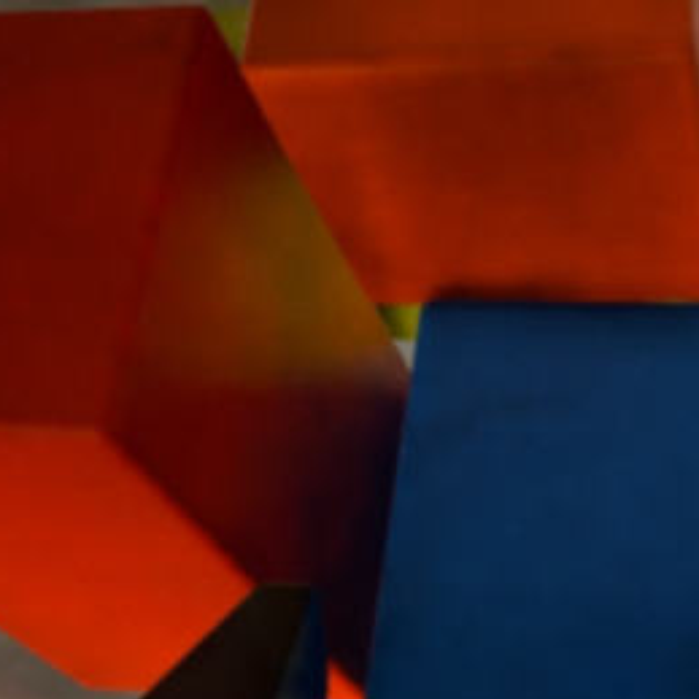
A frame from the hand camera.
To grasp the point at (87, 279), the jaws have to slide left.
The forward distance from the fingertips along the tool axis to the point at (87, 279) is 0.008 metres.
